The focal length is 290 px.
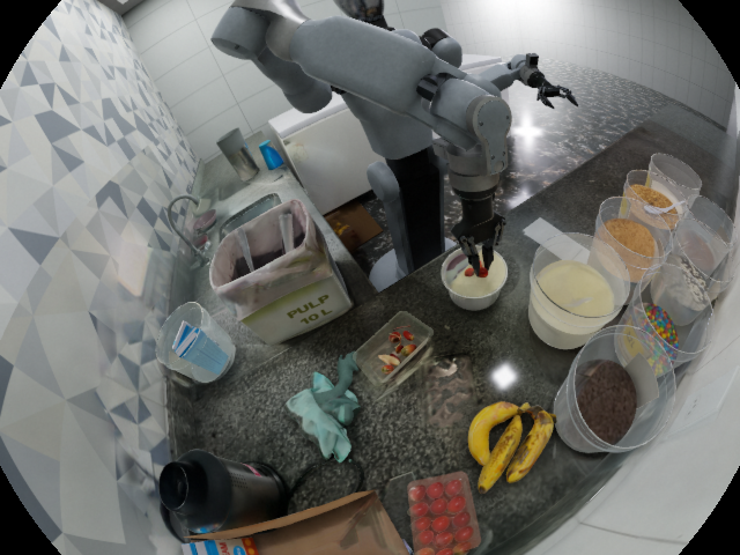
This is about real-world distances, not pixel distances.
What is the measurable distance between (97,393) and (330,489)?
479 mm

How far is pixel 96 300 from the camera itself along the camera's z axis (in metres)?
0.447

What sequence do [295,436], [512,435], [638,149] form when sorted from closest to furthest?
[512,435]
[295,436]
[638,149]

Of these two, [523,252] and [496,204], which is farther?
[496,204]

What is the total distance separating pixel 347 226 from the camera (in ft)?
7.438

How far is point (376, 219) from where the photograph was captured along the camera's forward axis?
2.260m

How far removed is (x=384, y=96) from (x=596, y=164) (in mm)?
922

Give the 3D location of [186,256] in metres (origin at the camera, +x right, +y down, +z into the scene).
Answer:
(-0.784, -0.092, 1.049)

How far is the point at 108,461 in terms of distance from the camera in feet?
0.875

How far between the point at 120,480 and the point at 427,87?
760 mm

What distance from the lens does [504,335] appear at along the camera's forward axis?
505 millimetres

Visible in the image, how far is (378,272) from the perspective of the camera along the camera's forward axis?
152.6cm

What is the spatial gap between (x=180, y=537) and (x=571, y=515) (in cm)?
63.9

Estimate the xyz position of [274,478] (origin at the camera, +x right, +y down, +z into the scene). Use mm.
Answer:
(-178, 375, 422)

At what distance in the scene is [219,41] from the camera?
270 mm

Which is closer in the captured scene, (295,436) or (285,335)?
(295,436)

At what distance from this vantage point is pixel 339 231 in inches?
88.55
